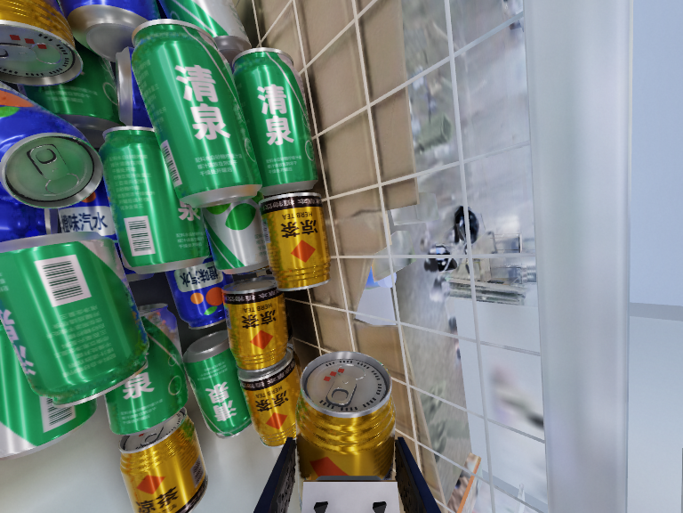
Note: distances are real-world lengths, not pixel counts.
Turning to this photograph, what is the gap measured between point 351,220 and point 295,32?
7.74 inches

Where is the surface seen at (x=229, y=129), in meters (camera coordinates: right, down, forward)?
(-0.081, -0.092, 0.179)

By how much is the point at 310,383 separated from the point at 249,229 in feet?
0.523

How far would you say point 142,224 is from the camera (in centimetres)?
19.3

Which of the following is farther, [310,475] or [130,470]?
[130,470]

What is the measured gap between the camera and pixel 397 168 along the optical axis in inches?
7.91

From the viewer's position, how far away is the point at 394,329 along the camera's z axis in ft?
0.795

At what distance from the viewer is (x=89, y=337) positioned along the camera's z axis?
167mm

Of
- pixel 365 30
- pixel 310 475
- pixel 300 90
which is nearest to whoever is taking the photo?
pixel 310 475

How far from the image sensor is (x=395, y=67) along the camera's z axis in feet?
0.603

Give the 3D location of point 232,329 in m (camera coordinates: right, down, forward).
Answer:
(-0.115, 0.076, 0.259)

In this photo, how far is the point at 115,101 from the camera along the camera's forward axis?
0.231 meters

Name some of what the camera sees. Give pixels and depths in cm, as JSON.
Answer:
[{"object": "gold can", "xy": [291, 227], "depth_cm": 23.0}, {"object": "green can", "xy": [180, 84], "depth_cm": 16.1}]

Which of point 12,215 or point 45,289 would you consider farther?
point 12,215

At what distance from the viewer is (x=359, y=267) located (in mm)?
255

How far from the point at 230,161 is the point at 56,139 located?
0.350ft

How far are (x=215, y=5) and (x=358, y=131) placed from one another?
0.579 feet

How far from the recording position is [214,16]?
22.5cm
